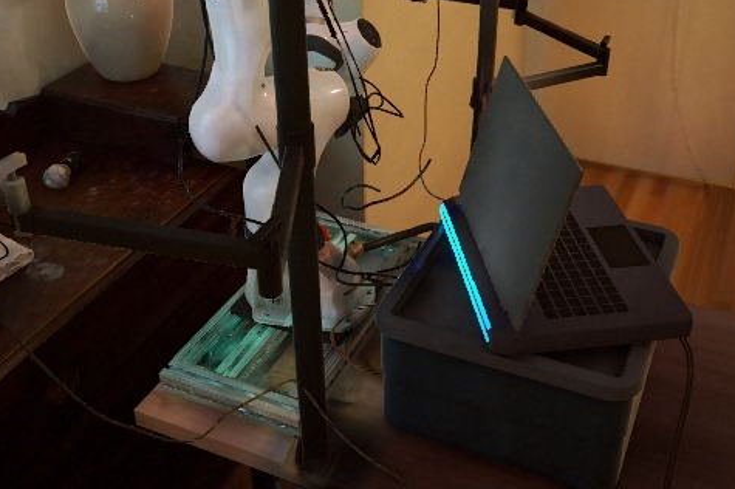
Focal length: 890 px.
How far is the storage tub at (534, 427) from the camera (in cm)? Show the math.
Actual size ~ 35.7 cm
Opposite edges: (382, 407), (635, 416)
Apparent size = sqrt((635 - 382)**2 + (416 - 407)**2) = 253 px
Depth = focal length * actual size / apparent size = 890 * 35.7 / 253 = 125.6 cm
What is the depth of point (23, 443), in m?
1.488
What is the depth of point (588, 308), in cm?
116.8
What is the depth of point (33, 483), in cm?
158.1
